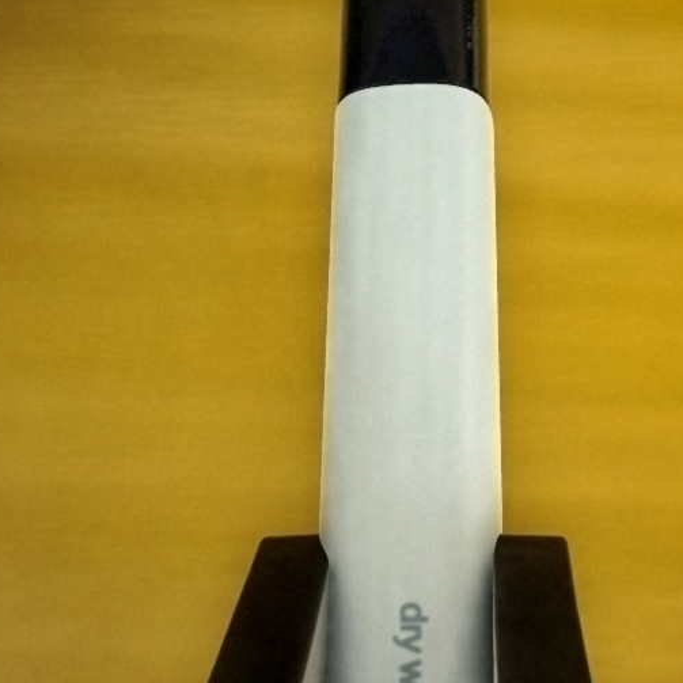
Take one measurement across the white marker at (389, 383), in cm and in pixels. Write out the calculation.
Actual size ≈ 1.7 cm
Edge pixels: (324, 383), (499, 383)
Size in the image = 499 - 324 = 175 px
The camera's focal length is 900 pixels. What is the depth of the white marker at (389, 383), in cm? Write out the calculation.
Depth = focal length * actual size / size in the image = 900 * 1.7 / 175 = 8.7 cm
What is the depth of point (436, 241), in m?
0.090
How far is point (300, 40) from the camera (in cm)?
15.5
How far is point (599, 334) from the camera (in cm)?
13.9
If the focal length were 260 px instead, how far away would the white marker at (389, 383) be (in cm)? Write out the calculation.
Depth = focal length * actual size / size in the image = 260 * 1.7 / 175 = 2.5 cm
